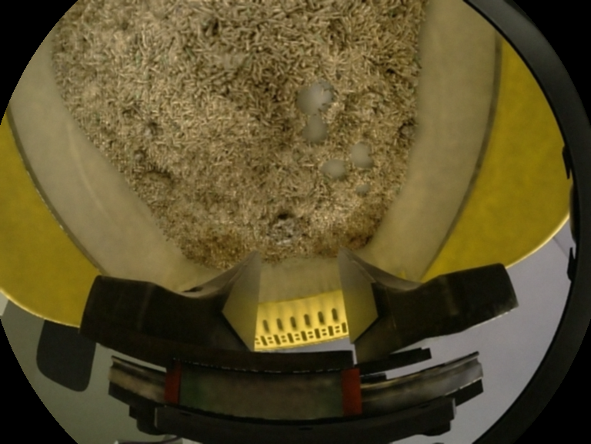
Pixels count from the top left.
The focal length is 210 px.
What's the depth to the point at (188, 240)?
20.8 centimetres
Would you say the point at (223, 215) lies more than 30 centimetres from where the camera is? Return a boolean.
False
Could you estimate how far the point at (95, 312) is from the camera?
3.0 centimetres
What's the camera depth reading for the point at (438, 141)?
11.7 centimetres
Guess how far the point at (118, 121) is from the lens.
10.3 centimetres
